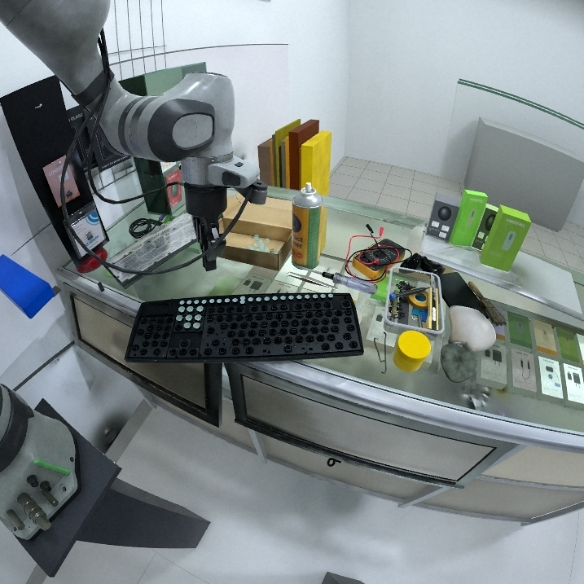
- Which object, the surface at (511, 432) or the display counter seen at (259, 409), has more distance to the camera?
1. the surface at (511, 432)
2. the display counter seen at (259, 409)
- 2
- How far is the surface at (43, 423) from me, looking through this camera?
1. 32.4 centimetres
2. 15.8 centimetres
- 1
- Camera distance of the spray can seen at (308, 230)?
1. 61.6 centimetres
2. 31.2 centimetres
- 1
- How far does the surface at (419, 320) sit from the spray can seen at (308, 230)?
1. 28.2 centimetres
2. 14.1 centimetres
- 1
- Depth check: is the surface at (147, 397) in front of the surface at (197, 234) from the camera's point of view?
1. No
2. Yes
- 1
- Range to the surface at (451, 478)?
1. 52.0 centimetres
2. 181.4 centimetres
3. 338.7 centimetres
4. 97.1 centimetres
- 1
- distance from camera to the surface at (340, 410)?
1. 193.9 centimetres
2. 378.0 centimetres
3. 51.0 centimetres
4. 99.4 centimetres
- 3
